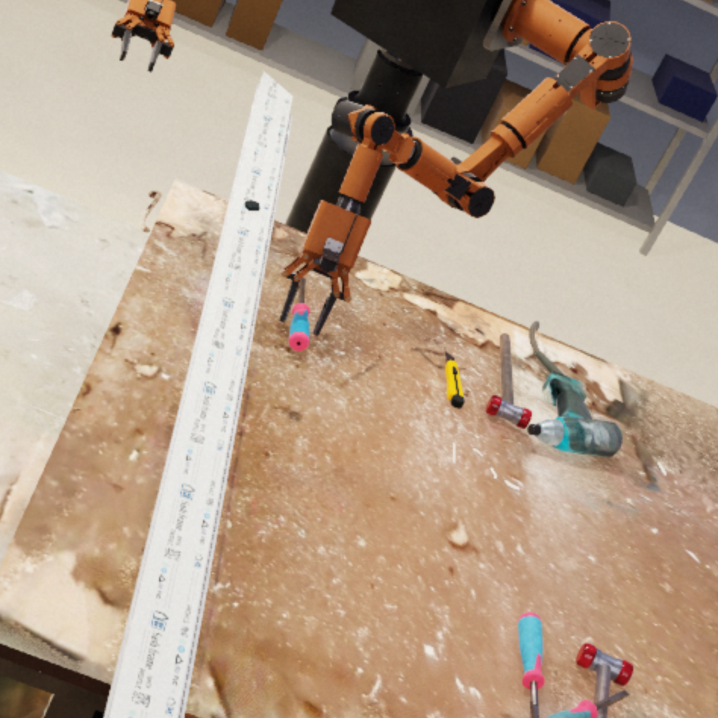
Input: Range to the red faced mallet at [514, 414]?
A: 8.3 feet
B: 14.1 feet
Output: A
Input: Looking at this photo, is point [320, 243] or point [167, 24] farther from where the picture was taken?
A: point [320, 243]
B: point [167, 24]
Output: B
Input: Estimate the distance between the camera and the teal impact driver at [570, 424].
A: 8.3 feet
B: 12.0 feet
Output: A
